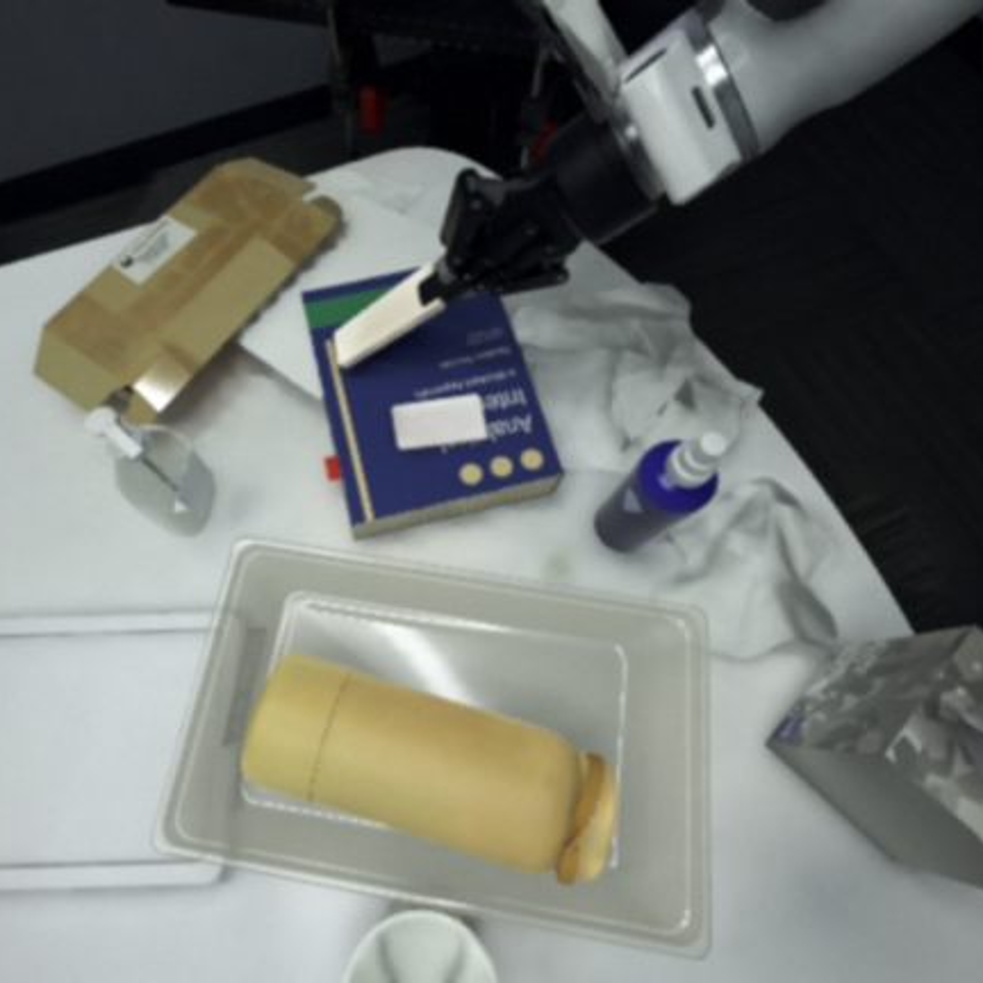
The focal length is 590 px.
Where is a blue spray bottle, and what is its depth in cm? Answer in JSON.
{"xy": [622, 529], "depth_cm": 46.3}
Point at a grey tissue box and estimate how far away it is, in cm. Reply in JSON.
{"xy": [959, 738], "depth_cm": 34.2}
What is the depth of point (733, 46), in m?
0.298
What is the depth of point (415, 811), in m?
0.373
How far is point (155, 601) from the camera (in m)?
0.507
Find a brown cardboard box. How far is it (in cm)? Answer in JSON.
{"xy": [208, 267], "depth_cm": 55.4}
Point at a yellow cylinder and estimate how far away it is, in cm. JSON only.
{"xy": [449, 767], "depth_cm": 37.4}
